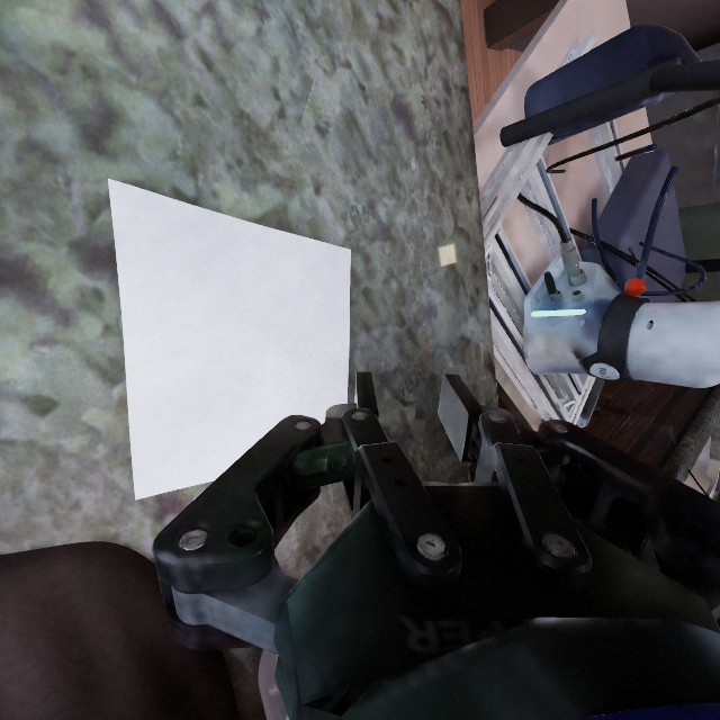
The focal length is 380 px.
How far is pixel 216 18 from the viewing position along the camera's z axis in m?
0.215

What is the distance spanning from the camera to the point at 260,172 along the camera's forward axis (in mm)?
241

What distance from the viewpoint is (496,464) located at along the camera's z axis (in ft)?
0.338

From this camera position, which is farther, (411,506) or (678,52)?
(678,52)

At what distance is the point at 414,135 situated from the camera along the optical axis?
0.317 metres

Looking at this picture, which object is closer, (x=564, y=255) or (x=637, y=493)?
(x=637, y=493)

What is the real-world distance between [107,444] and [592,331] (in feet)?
1.913

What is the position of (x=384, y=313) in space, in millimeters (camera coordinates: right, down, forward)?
(20, -39, 319)

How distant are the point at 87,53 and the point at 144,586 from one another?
27.9 centimetres

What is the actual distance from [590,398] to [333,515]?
0.755 metres

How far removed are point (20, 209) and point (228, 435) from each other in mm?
155

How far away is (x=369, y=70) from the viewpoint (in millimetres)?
282

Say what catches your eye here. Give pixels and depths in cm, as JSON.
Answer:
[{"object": "white paper", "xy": [226, 297], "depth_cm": 23.3}]

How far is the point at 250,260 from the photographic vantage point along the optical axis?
24.0 centimetres

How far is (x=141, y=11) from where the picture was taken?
0.193 m

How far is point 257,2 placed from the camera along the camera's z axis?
0.228 metres

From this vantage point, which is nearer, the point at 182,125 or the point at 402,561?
the point at 402,561

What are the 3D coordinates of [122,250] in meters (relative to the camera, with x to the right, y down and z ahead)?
(-0.124, -0.057, 0.197)
